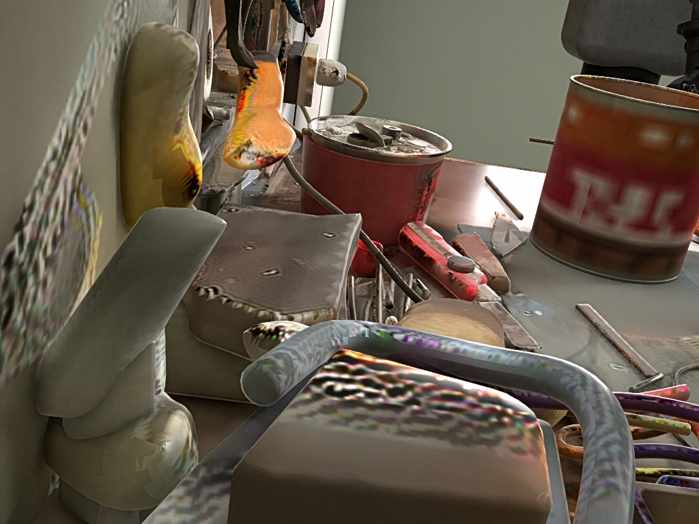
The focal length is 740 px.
How far away does the yellow bottle seen at (159, 82) sit from the point where this was shot, in centimeters? -> approx. 33.7cm
Depth order question: does pixel (468, 442) come after the red utility knife seen at (424, 241) going away from the camera? -> no
Who's farther from the camera here, the red brown tin can seen at (590, 205) or pixel (484, 377)? -> the red brown tin can seen at (590, 205)
What's the as-the-crow-flies distance from the yellow bottle seen at (159, 82) to the red utility knife seen at (424, 241), in centimeters? -> approx. 32.9cm
Is it the case that pixel (581, 41) is closer to the camera than pixel (292, 324)? -> no
Estimate depth: pixel (130, 106). In centimeters, please. -> approx. 34.4cm
Pixel (211, 453) vs pixel (622, 10), which is nearer the lens? -> pixel (211, 453)
dist the red brown tin can seen at (590, 205) to pixel (622, 10), in centimeters? -> approx. 64.3cm
